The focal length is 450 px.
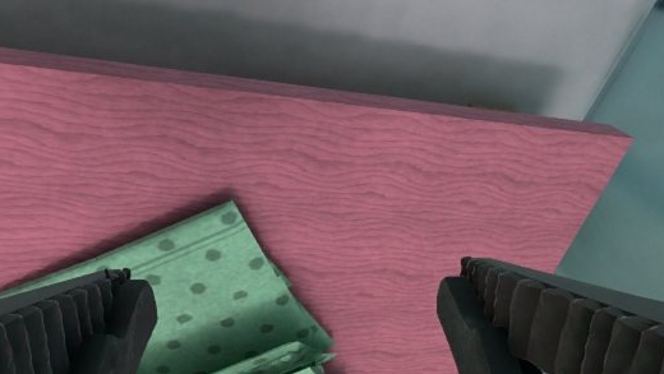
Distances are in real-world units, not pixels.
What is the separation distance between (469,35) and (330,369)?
265mm

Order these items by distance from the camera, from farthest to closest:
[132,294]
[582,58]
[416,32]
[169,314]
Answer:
[582,58] > [416,32] > [169,314] > [132,294]

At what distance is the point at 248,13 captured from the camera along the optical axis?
273 millimetres

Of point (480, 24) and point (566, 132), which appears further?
point (480, 24)

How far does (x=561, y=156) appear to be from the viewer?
286 mm

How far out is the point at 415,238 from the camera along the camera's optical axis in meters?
0.294

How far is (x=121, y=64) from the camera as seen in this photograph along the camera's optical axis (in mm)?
206

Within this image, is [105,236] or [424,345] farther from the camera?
[424,345]

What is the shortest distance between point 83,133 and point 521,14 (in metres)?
0.294

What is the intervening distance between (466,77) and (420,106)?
0.107 metres

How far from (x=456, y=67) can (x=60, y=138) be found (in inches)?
10.32

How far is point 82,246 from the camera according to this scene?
23.6cm

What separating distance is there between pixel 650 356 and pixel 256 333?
262mm

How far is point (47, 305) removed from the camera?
0.203 ft

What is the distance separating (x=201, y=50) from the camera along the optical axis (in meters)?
0.278

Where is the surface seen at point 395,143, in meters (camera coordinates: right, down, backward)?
(0.034, -0.024, -0.250)

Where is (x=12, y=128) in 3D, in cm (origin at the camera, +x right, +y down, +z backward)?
(-14.5, -2.7, -19.3)

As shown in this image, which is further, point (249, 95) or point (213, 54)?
point (213, 54)

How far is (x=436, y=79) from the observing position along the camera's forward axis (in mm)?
333

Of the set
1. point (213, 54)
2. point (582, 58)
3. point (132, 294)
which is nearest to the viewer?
point (132, 294)

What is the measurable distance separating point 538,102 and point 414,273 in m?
0.176

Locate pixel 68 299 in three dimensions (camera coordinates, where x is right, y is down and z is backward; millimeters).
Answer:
(-40, 17, -66)

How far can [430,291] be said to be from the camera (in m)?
0.327
